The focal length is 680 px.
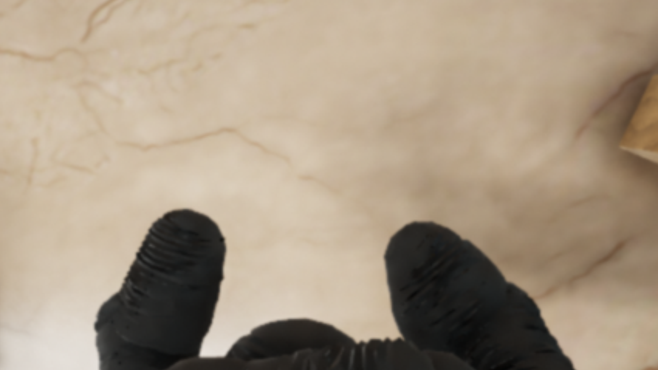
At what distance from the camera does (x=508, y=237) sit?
0.20 metres

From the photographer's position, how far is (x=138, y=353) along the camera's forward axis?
0.13 metres

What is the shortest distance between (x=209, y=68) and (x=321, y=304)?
3.21 inches

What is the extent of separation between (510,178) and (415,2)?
0.195ft

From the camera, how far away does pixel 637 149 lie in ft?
0.59

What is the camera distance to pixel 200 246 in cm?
13.1

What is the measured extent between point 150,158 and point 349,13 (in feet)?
0.25

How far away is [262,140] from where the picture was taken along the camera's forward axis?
0.693ft

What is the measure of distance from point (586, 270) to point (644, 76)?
5.8 cm

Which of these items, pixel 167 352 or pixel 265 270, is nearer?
pixel 167 352

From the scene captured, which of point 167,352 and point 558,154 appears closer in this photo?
point 167,352

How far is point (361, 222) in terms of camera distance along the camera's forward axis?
0.21 metres

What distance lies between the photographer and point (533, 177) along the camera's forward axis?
0.20 m

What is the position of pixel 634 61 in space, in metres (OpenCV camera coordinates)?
(0.087, -0.035, 0.196)

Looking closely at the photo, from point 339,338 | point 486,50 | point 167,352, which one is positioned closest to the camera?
point 339,338

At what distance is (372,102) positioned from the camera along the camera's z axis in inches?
8.11

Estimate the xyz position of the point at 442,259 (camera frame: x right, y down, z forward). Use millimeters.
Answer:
(21, 14, 127)

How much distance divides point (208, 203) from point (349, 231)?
46 millimetres

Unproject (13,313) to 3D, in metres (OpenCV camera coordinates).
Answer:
(-0.107, 0.043, 0.228)

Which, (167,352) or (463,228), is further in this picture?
(463,228)

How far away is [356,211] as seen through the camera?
210 millimetres

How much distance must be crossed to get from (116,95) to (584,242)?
151mm

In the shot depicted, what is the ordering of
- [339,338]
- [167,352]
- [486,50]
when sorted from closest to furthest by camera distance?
[339,338] → [167,352] → [486,50]
